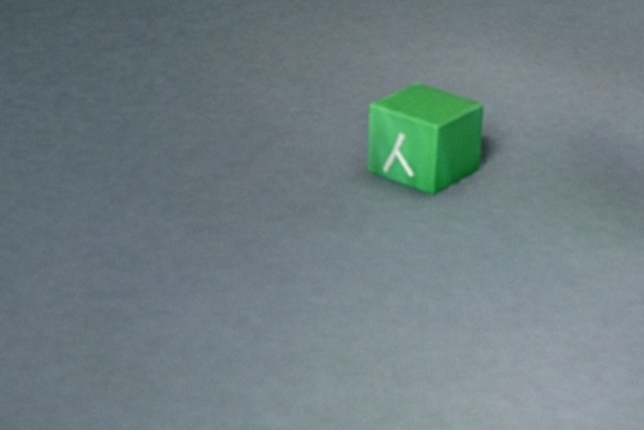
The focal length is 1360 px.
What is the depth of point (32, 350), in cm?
36.9
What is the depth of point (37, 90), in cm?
52.7
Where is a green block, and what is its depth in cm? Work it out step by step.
Pixel: (431, 161)
Endpoints: (368, 134), (480, 142)
Size in the image = sqrt((480 - 368)^2 + (142 - 134)^2) = 112 px
True size: about 4.0 cm
Depth = focal length * true size / size in the image = 1360 * 4.0 / 112 = 48.6 cm
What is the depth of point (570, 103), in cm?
54.5
